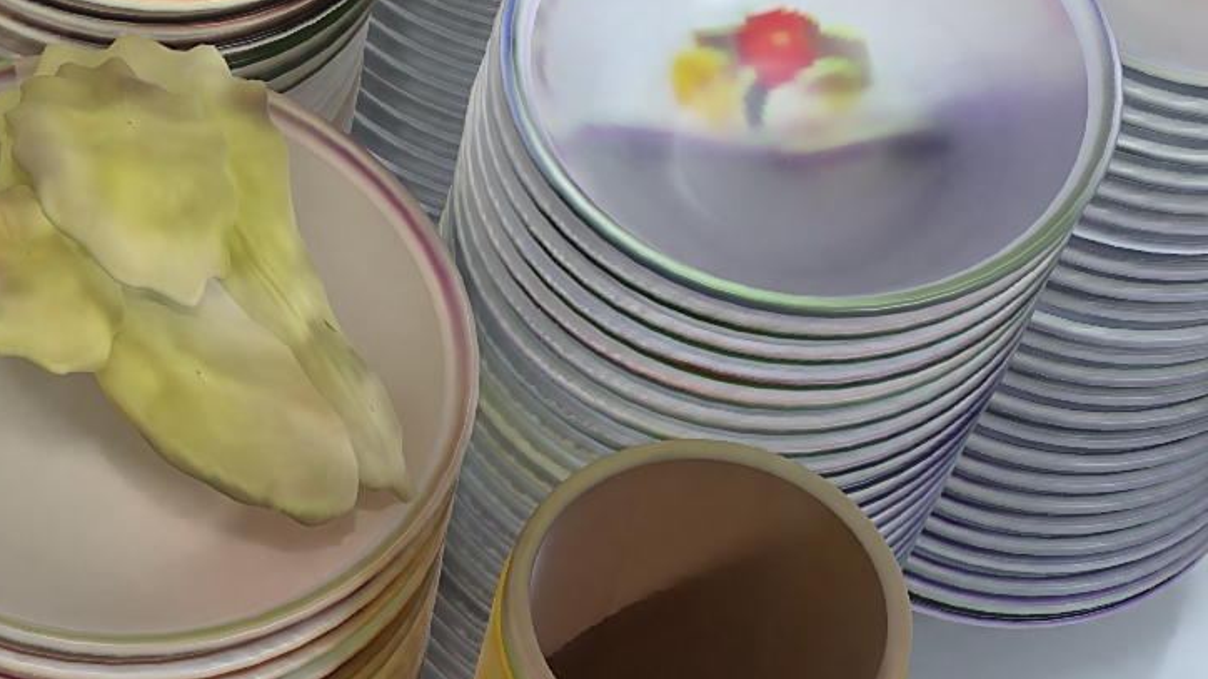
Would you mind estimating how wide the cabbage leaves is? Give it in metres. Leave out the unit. 0.07
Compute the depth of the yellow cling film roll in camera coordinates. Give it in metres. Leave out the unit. 1.43
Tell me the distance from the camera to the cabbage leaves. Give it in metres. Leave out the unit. 1.42
